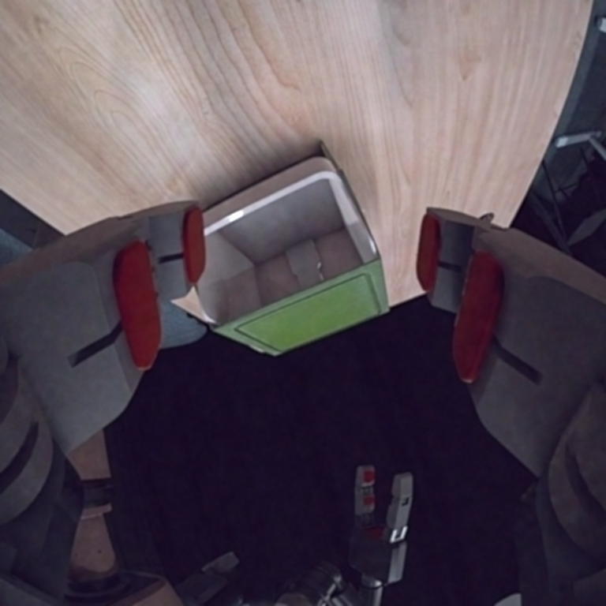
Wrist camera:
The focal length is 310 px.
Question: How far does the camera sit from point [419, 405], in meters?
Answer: roughly 1.353 meters

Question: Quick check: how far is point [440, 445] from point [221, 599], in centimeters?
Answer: roughly 117.9 centimeters

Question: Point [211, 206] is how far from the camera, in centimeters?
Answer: roughly 27.9 centimeters

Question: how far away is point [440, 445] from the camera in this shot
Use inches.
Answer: roughly 49.1 inches

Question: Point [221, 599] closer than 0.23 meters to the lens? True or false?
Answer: false

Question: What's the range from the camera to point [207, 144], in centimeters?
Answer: roughly 21.7 centimeters

